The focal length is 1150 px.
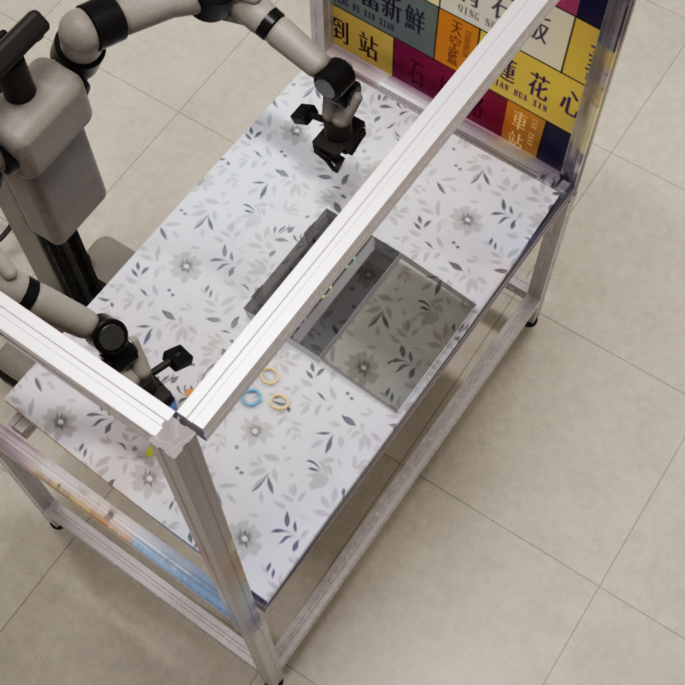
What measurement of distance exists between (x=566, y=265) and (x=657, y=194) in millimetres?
377

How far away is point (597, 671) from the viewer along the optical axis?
283.4 cm

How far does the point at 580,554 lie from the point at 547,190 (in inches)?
38.67

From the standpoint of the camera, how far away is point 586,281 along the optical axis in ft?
10.865

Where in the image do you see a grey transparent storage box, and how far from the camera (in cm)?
[362, 330], 238.9 cm

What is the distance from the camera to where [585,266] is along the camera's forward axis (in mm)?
3333

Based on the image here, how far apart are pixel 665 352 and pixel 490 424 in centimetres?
54.5

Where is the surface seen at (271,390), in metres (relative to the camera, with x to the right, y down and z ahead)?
(-0.145, 0.099, 2.355)

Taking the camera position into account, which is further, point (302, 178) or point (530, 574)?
point (530, 574)

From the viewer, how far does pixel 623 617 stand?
2891 millimetres

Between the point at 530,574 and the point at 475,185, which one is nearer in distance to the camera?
the point at 475,185

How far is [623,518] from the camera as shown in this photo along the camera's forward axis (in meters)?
3.003

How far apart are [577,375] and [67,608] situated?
4.901ft

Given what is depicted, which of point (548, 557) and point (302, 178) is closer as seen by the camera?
point (302, 178)

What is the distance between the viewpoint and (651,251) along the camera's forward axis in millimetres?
3353

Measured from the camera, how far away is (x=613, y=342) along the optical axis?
10.584 feet

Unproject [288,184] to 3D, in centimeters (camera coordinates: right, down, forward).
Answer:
(-12.1, -35.3, 257.4)

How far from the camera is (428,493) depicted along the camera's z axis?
3039mm
